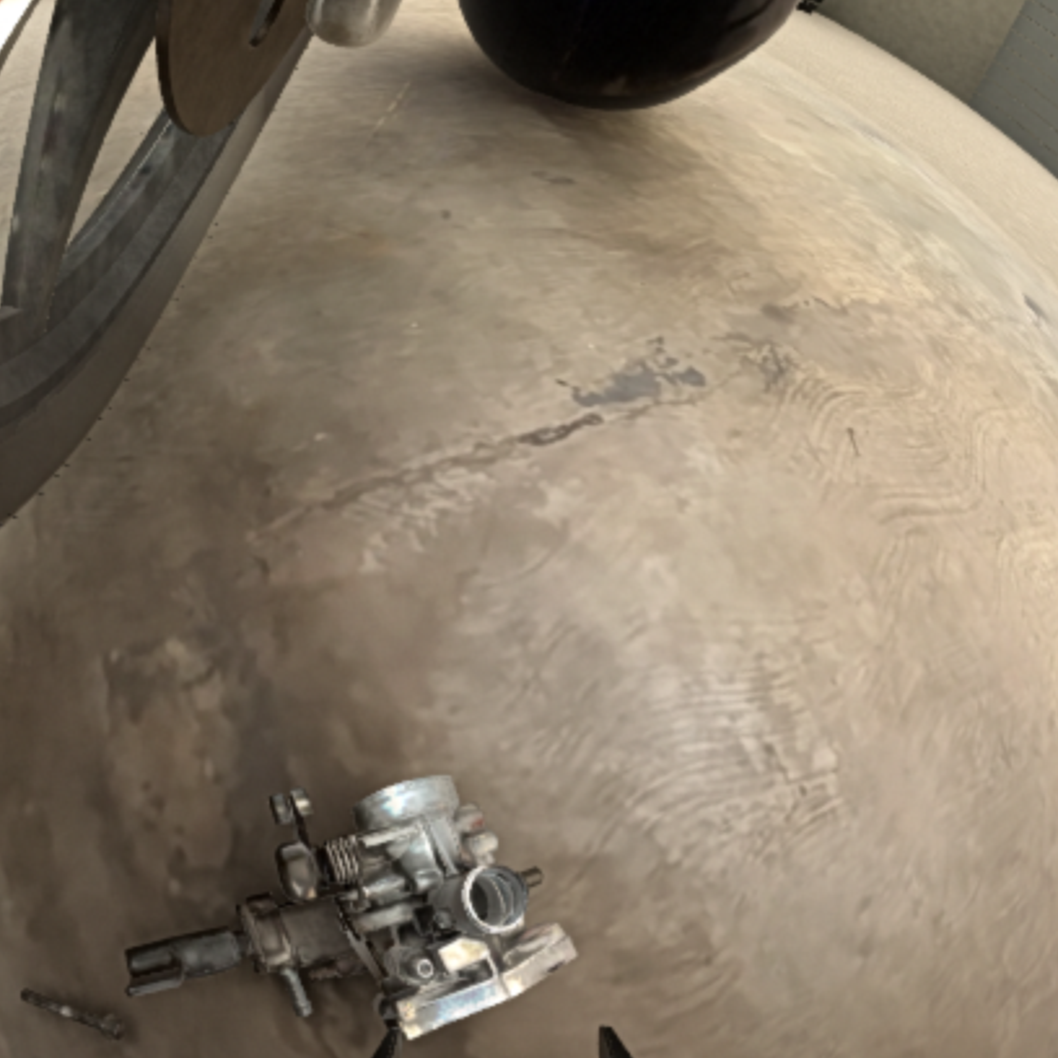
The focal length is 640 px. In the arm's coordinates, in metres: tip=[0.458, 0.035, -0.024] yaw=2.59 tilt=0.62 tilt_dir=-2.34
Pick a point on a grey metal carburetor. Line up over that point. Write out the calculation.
Grey metal carburetor: pixel (398, 885)
Spot straight below the gripper: (470, 993)
Gap right in the picture ≈ -0.020 m
Gap up in the picture ≈ 0.031 m
Picture right, in the arm's axes = (cos(yaw), sin(yaw)) = (cos(2.59), sin(2.59)) = (-0.852, 0.524)
Picture up, in the arm's axes = (-sin(yaw), cos(yaw)) = (-0.524, -0.852)
Move = gap right × picture right + gap up × picture up = -0.020 × (-0.852, 0.524) + 0.031 × (-0.524, -0.852) = (0.001, -0.037) m
Target = tip + move = (0.458, 0.035) + (0.001, -0.037) = (0.459, -0.002) m
Distance to move = √(0.001² + (-0.037)²) = 0.037 m
Lined up before moving (within 0.02 m)? 0.037 ≥ 0.02, so no
